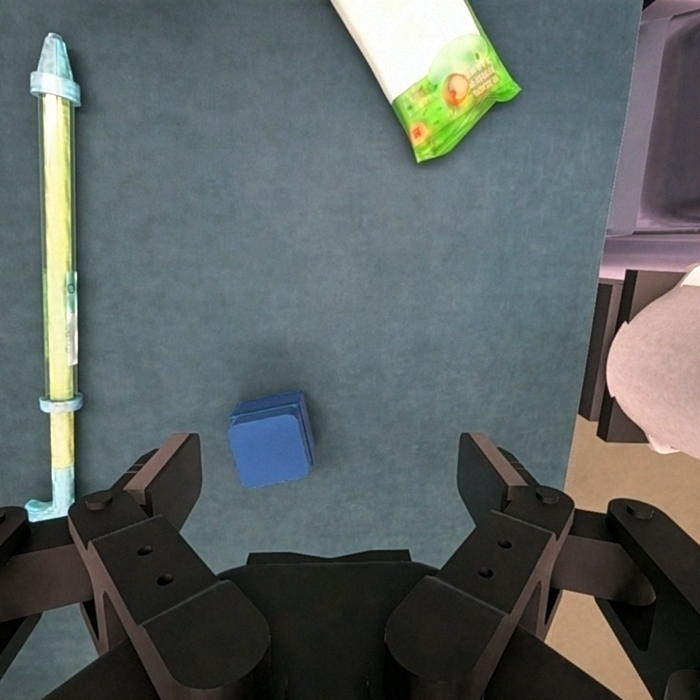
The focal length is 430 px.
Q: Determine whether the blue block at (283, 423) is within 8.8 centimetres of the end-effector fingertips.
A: No
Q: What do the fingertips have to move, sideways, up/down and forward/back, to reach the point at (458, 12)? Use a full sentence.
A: The displacement from the fingertips to the point at (458, 12) in the end-effector frame is 10 centimetres to the right, 25 centimetres up and 23 centimetres forward.
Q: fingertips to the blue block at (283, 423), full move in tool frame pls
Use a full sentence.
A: Measured from the fingertips in the gripper's frame, the blue block at (283, 423) lies 4 centimetres to the left, 7 centimetres down and 20 centimetres forward.
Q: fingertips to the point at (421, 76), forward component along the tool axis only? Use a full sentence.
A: The approach-axis offset between the TCP and the point at (421, 76) is 23 centimetres.
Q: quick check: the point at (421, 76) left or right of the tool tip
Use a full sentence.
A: The point at (421, 76) lies to the gripper's right.
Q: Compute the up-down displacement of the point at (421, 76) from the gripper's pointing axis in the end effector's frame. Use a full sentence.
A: The end-effector-frame vertical offset from the gripper line to the point at (421, 76) comes out to 20 centimetres up.
